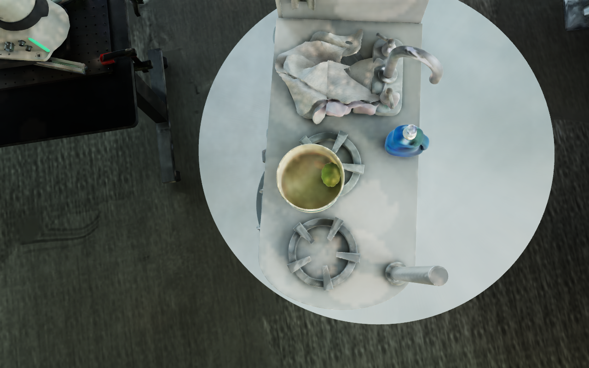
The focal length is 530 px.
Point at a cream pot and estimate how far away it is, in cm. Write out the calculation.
Position in the image: (308, 194)
Edges: (286, 153), (334, 202)
Span in the image = sqrt((334 - 286)**2 + (202 - 153)**2) = 69 px
Actual span ~ 12.6 cm
Depth = focal length * actual span / span in the image = 530 * 12.6 / 69 = 96.8 cm
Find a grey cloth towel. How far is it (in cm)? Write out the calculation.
Position in the image: (329, 79)
Edges: (285, 83), (374, 68)
Span in the image = sqrt((374 - 285)**2 + (83 - 68)**2) = 90 px
Actual span ~ 18.1 cm
Depth = focal length * actual span / span in the image = 530 * 18.1 / 90 = 106.6 cm
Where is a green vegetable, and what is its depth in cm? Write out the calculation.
Position in the image: (330, 172)
Edges: (330, 162), (330, 186)
Span in the image = 186 - 162 = 24 px
Actual span ~ 4.5 cm
Depth = focal length * actual span / span in the image = 530 * 4.5 / 24 = 99.4 cm
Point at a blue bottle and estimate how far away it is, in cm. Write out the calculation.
Position in the image: (409, 146)
Edges: (386, 138), (429, 143)
Span in the image = sqrt((429 - 386)**2 + (143 - 138)**2) = 43 px
Actual span ~ 8.0 cm
Depth = focal length * actual span / span in the image = 530 * 8.0 / 43 = 98.6 cm
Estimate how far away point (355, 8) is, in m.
1.052
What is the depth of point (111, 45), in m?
1.433
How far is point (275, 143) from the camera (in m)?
1.066
